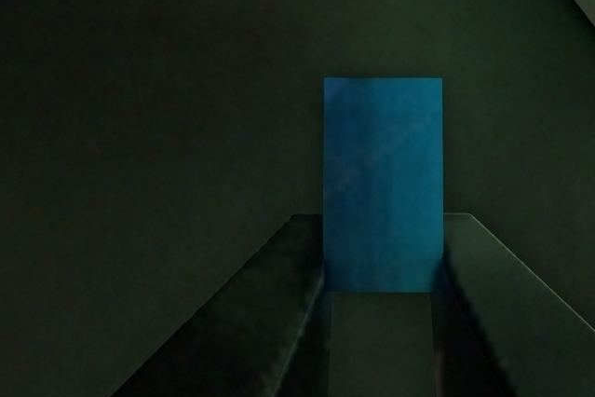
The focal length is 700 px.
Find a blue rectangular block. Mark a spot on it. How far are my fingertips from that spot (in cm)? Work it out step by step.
Where the fingertips would meet: at (373, 252), depth: about 8.1 cm
Blue rectangular block: at (380, 184), depth: about 6.8 cm
Ahead = object depth - fingertip depth = 6.8 - 8.1 = -1.3 cm
Right of the fingertips: about 0.1 cm
Down from the fingertips: about -0.8 cm
Distance = sqrt(ahead^2 + right^2 + down^2) = sqrt((-1.3)^2 + 0.1^2 + (-0.8)^2) = 1.5 cm
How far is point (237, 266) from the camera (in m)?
0.109
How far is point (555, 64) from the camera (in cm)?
11.2
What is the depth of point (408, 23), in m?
0.112
